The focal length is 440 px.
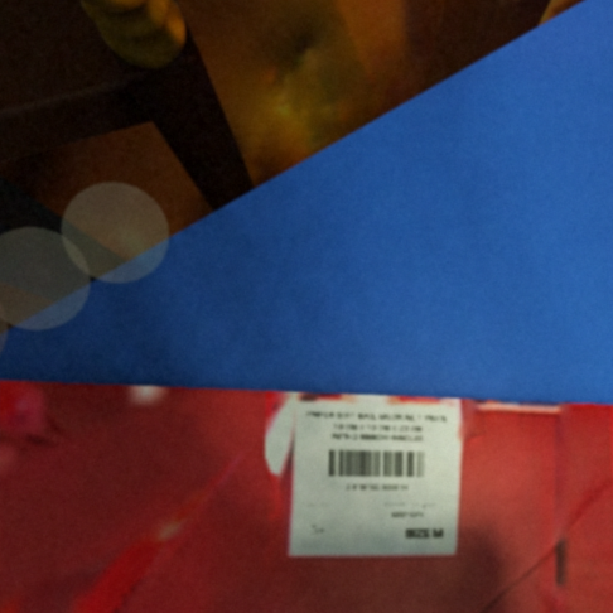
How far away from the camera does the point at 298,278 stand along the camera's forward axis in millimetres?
129

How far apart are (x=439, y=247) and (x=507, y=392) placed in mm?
46

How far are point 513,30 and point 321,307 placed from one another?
0.404m

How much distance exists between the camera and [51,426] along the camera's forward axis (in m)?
0.124

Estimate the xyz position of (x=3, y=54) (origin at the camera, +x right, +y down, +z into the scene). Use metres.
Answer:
(-0.207, -0.167, 0.440)

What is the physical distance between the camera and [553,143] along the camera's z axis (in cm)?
13.2

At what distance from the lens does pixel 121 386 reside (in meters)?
0.125

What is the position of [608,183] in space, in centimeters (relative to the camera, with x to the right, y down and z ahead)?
(9.2, -3.6, 12.7)

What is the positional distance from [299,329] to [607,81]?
11.8 centimetres

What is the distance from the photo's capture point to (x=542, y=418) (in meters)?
0.111

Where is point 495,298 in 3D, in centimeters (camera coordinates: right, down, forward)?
(5.6, -0.2, 12.3)

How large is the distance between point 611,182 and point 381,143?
69 millimetres

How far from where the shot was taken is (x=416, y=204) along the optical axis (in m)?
0.131

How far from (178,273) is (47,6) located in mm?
399

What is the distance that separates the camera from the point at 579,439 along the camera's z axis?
4.27 inches

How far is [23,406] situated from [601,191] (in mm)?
169

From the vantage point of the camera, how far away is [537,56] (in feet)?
0.454

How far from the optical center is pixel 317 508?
112 mm
